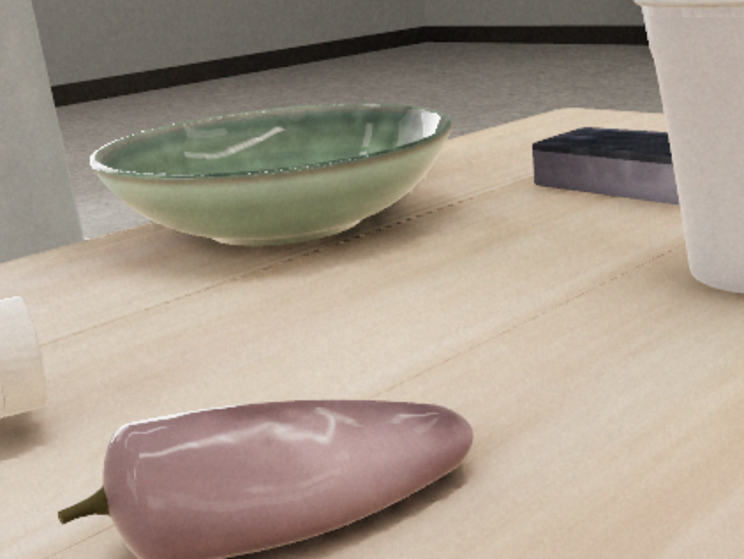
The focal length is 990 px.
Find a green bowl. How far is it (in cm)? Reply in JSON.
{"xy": [203, 194], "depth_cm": 48.0}
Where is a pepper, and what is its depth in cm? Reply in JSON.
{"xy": [230, 508], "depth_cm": 24.7}
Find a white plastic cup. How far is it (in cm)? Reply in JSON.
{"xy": [739, 134], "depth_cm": 38.5}
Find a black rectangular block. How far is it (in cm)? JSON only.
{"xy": [586, 170], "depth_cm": 59.1}
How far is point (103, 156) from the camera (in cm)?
56.0
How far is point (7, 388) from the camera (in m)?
0.322
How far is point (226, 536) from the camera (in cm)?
24.8
